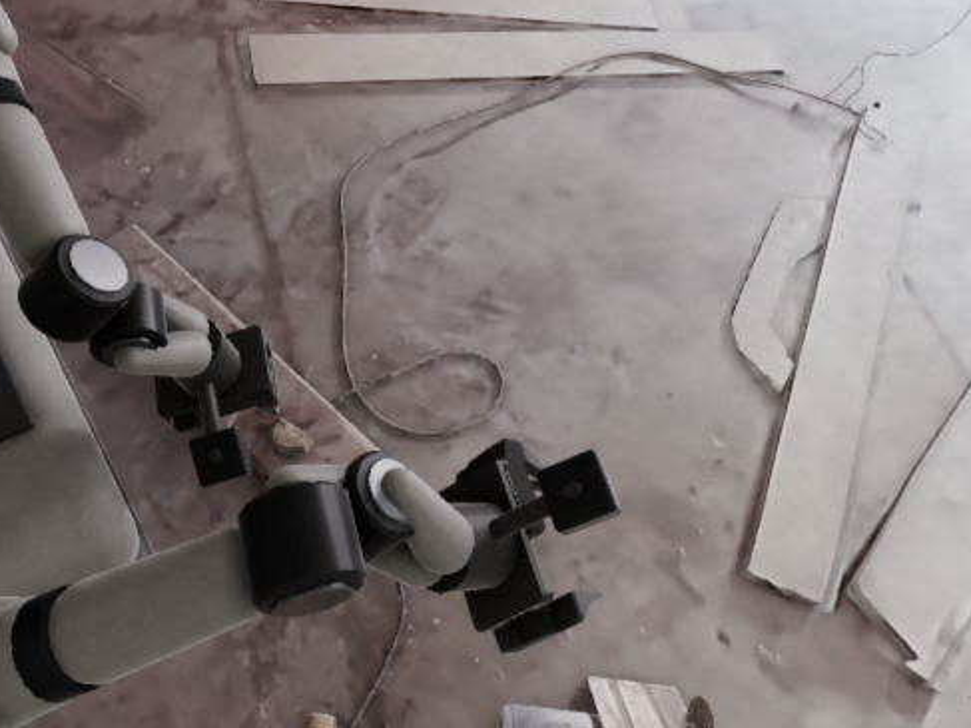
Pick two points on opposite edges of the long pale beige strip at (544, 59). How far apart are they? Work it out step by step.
True span: about 83.8 cm
Opposite edges: (251, 63), (775, 56)
Span in pixels = sqrt((775 - 251)^2 + (63 - 56)^2) = 524 px
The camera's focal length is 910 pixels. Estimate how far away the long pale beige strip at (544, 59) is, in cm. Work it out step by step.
Depth = focal length * true span / span in pixels = 910 * 83.8 / 524 = 145.5 cm
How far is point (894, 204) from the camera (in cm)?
136.1
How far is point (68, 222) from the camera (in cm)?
67.0
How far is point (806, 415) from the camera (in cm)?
114.3
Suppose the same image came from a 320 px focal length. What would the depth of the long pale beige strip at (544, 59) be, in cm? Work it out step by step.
Depth = focal length * true span / span in pixels = 320 * 83.8 / 524 = 51.2 cm
